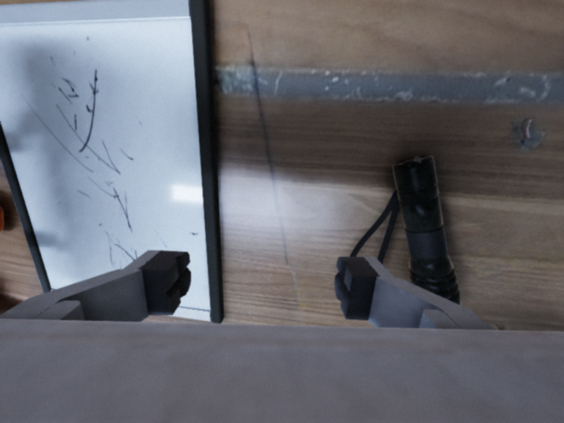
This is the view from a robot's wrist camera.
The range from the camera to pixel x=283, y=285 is 8.3 in.
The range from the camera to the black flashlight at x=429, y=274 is 6.3 in.
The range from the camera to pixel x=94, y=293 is 2.3 in.
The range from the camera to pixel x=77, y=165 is 7.8 in.
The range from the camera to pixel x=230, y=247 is 8.2 in.
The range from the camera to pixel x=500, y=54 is 5.6 in.
